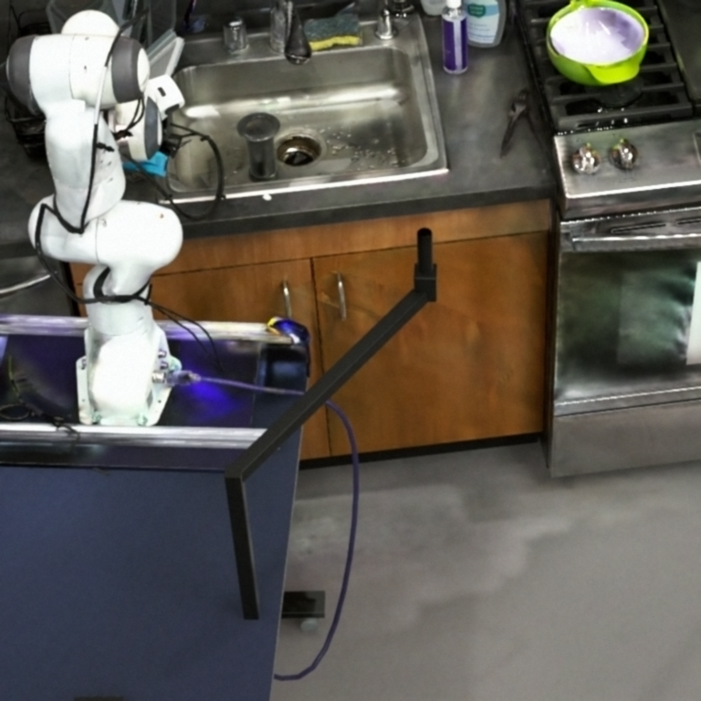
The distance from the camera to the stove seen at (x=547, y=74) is 12.7 ft.
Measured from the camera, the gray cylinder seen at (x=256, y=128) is 13.1 ft away.
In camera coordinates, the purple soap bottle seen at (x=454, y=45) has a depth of 13.0 ft.
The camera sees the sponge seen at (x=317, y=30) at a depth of 13.4 ft.
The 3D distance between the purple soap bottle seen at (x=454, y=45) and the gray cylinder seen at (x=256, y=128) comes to 1.4 ft.
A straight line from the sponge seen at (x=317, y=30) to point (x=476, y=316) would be 2.1 ft long.
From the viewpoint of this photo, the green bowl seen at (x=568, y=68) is 12.3 ft away.
